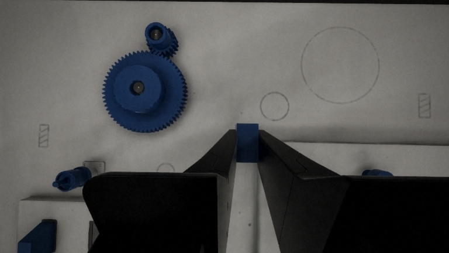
distance gripper fingertips→the blue gear @ x=165, y=43, in centimeters? Answer in JSON.
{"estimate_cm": 9}

distance gripper fingertips→the large blue gear @ x=157, y=98, in centimeters? Answer in JSON.
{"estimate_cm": 7}

